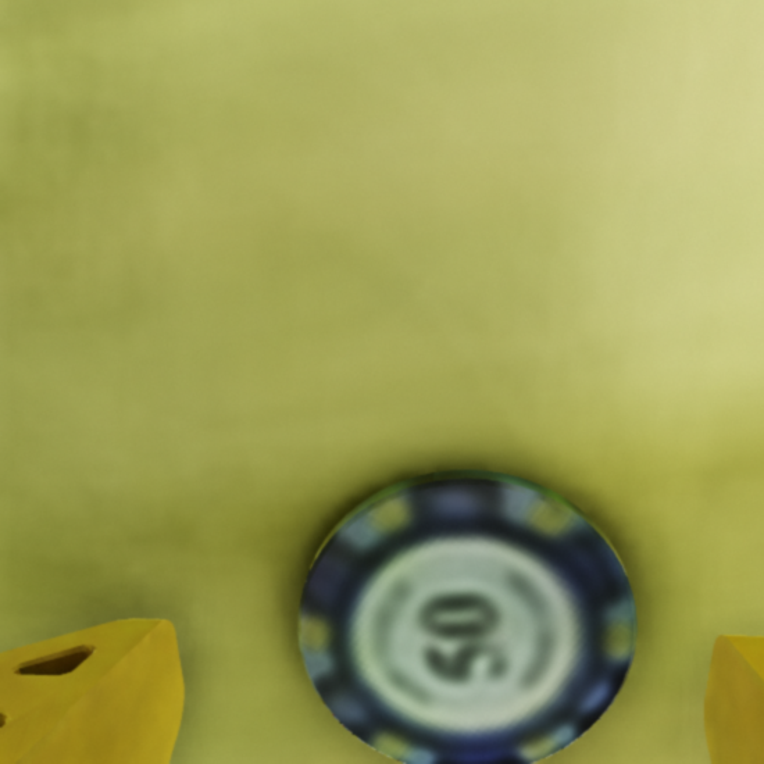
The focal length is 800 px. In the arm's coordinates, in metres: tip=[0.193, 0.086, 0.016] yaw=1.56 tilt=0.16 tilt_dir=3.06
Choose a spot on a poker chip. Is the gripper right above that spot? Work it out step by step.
Poker chip: pixel (478, 574)
Where the gripper would land: (438, 629)
Error right in the image ≈ 0.004 m
Error up in the image ≈ 0.007 m
Image right, in the arm's axes = (cos(yaw), sin(yaw)) = (cos(1.56), sin(1.56)) = (0.011, 1.000)
Image up, in the arm's axes = (-sin(yaw), cos(yaw)) = (-1.000, 0.011)
Move = error right × image right + error up × image up = 0.004 × (0.011, 1.000) + 0.007 × (-1.000, 0.011) = (-0.007, 0.004) m
Goal = tip + move = (0.193, 0.086) + (-0.007, 0.004) = (0.186, 0.090) m
Length of the move = √((-0.007)² + 0.004²) = 0.008 m
Lined up (within 0.02 m)? 0.008 < 0.02, so yes
